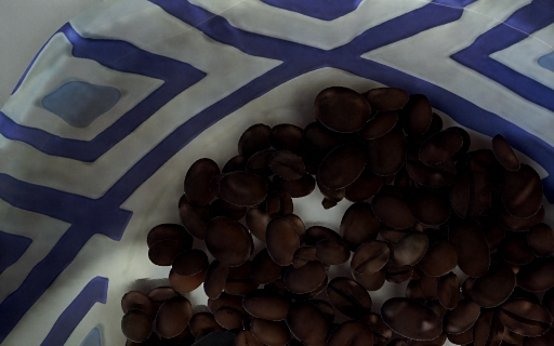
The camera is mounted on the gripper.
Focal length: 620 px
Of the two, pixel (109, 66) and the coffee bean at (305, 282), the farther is the coffee bean at (305, 282).
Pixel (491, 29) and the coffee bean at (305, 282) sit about 6.2 centimetres from each other.
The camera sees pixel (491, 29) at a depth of 10.8 centimetres.
